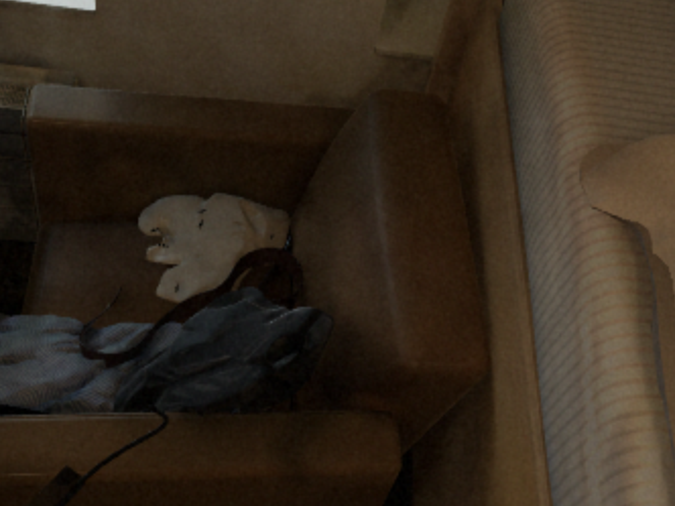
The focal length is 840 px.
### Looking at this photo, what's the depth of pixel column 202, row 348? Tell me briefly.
The depth is 133 cm.

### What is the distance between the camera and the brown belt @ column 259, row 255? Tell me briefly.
Maybe 168 cm.

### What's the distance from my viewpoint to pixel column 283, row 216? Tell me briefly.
Approximately 181 cm.

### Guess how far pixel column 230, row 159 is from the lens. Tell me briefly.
Estimated at 168 cm.

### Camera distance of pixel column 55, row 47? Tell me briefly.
The camera is 174 cm from pixel column 55, row 47.

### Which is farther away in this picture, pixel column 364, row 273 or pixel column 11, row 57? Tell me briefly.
Pixel column 11, row 57 is more distant.

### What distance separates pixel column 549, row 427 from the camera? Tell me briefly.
Its depth is about 98 cm.

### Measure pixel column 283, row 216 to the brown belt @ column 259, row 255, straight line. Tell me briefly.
~16 cm

